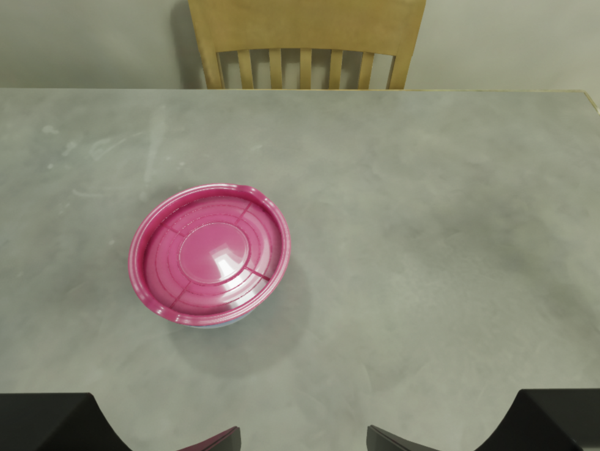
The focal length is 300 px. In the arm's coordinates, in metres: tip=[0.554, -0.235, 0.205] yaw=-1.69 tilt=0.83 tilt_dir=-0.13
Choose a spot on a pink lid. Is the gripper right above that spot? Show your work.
Pink lid: at (188, 253)
Spot straight below the gripper: (301, 420)
Error right in the image ≈ -0.129 m
Error up in the image ≈ 0.169 m
Image right, in the arm's axes = (cos(yaw), sin(yaw)) = (cos(-1.69), sin(-1.69)) = (-0.119, -0.993)
Image up, in the arm's axes = (-sin(yaw), cos(yaw)) = (0.993, -0.119)
Move = error right × image right + error up × image up = -0.129 × (-0.119, -0.993) + 0.169 × (0.993, -0.119) = (0.183, 0.108) m
Target = tip + move = (0.554, -0.235) + (0.183, 0.108) = (0.737, -0.127) m
Length of the move = √(0.183² + 0.108²) = 0.212 m
Lined up (within 0.02 m)? 0.212 ≥ 0.02, so no
